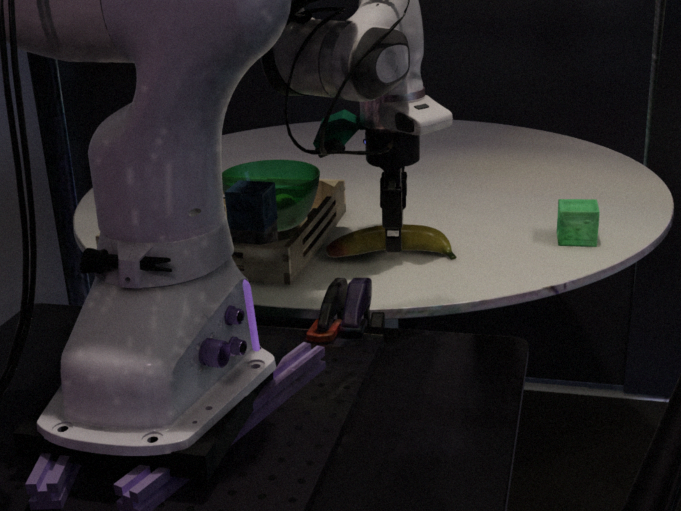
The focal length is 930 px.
(1) Tell me how much more distant the point at [11, 86] is than the blue block at [250, 215]. Tell me briefly.
Solution: Approximately 95 cm.
(2) Tell me whether the point at [552, 393] is closer to the camera than the green block at [581, 231]. True or false?
Solution: False.
(3) Let me know whether the point at [592, 163] is farther from the camera than 300 cm. True or false?
Solution: False.
